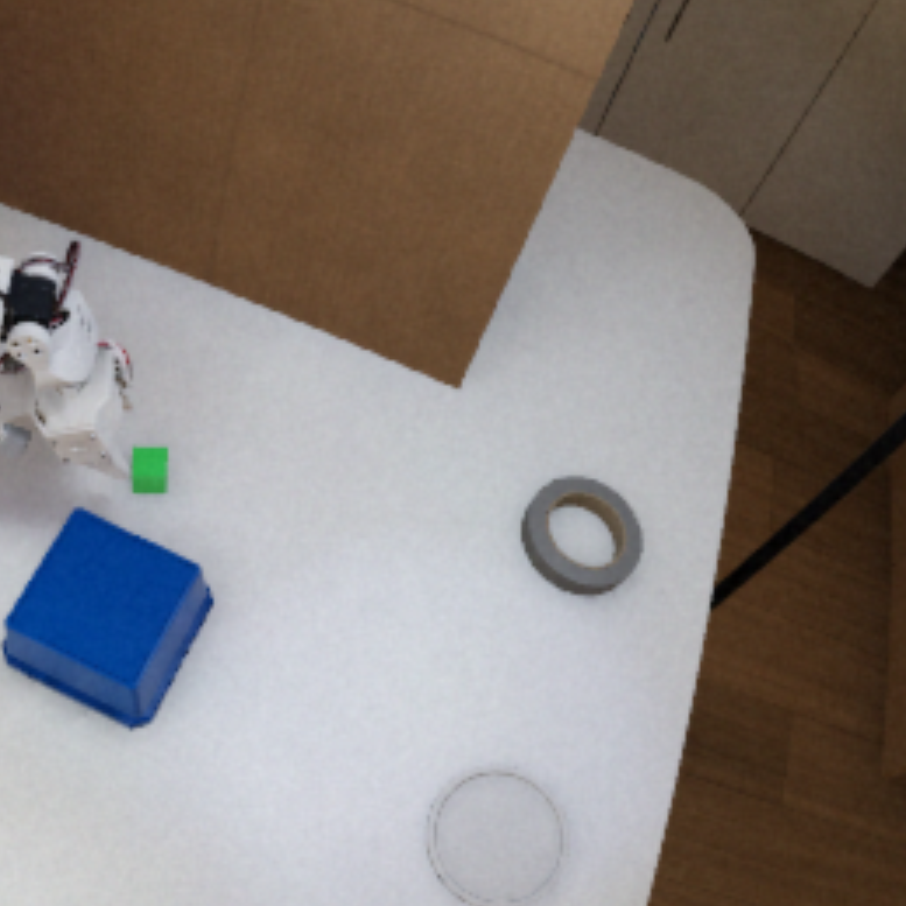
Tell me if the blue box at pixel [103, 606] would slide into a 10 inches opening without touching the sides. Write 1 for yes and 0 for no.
1
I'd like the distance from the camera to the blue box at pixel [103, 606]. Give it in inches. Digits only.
22.4
